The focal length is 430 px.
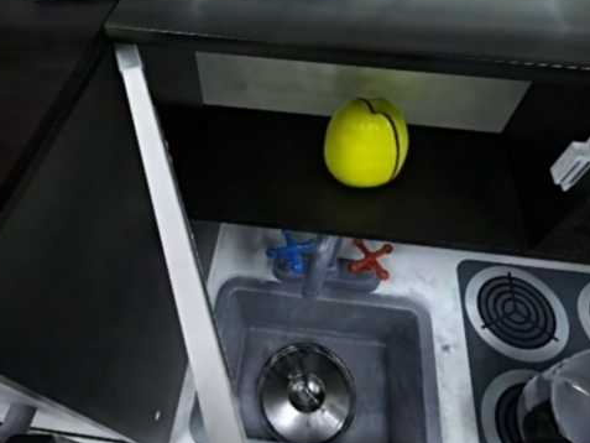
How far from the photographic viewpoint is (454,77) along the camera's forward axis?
355 millimetres

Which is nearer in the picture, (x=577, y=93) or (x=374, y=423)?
(x=577, y=93)

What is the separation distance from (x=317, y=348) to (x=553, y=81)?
16.75 inches

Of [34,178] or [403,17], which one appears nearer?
[34,178]

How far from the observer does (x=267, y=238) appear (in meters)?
0.570

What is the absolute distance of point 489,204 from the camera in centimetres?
35.6

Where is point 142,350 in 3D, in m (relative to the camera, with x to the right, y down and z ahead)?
(-0.114, 0.096, 0.321)

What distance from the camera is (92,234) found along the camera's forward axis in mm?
218

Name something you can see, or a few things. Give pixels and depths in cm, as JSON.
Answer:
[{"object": "steel lid", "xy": [298, 359], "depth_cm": 54.8}, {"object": "microwave door", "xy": [189, 288], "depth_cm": 14.2}]

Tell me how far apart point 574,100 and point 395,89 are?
131mm

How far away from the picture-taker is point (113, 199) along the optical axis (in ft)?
0.778

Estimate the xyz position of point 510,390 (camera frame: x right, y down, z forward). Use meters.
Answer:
(0.230, 0.180, 0.483)

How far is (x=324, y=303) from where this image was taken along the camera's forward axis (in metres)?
0.531

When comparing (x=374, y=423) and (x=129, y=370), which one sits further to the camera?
(x=374, y=423)

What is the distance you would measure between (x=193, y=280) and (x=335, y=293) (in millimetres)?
400

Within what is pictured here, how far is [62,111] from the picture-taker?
179 mm

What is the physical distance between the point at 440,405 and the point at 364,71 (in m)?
0.351

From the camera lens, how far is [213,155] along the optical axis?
370mm
